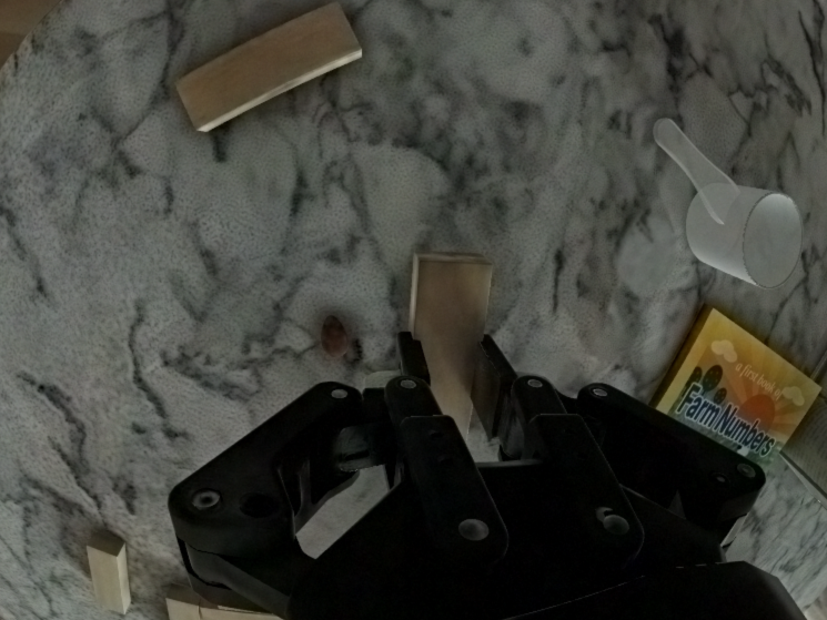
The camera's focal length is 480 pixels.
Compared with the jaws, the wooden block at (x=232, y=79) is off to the left.
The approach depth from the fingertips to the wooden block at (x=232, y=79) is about 40 millimeters.
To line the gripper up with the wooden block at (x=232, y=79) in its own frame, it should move 81 millimeters left and 103 millimeters up.
